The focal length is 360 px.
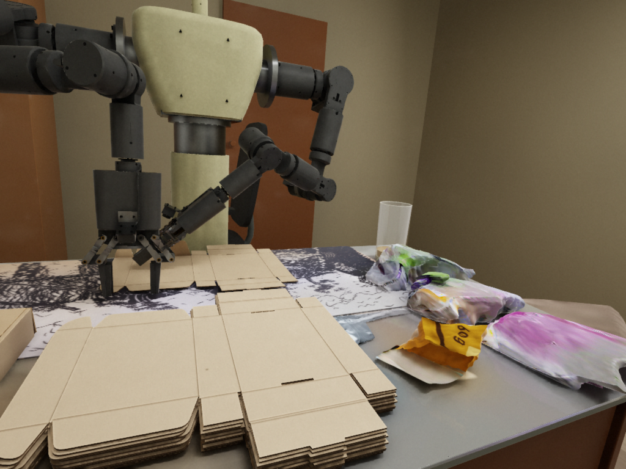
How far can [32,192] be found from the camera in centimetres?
204.1

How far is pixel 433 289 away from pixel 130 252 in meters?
0.66

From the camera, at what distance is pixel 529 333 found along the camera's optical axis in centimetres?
50.9

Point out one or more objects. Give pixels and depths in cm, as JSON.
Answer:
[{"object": "brown flat cardboard blank", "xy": [263, 271], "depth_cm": 79.2}, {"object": "yellow package", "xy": [463, 346], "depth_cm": 44.0}, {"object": "flat box blank", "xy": [247, 357], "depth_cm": 42.6}, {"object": "shiny silver-grey strip", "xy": [353, 323], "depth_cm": 58.6}]

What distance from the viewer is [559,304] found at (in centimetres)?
106.4

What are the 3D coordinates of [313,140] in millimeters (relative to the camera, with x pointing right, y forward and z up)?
(3, 1036, 272)

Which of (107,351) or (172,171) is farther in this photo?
(172,171)

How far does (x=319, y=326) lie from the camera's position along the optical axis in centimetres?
51.4

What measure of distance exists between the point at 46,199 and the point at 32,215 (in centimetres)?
15.0

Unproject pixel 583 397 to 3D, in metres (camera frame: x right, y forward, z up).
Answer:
(0.333, 0.443, -0.201)

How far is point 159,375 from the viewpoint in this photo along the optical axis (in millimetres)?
383

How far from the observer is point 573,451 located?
1.730 feet

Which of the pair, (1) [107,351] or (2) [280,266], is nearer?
(1) [107,351]

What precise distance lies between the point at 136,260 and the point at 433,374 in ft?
1.98

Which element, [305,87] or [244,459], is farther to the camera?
[305,87]

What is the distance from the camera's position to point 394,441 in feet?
1.16

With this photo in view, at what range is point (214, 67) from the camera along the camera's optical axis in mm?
880

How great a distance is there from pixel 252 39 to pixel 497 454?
971 mm
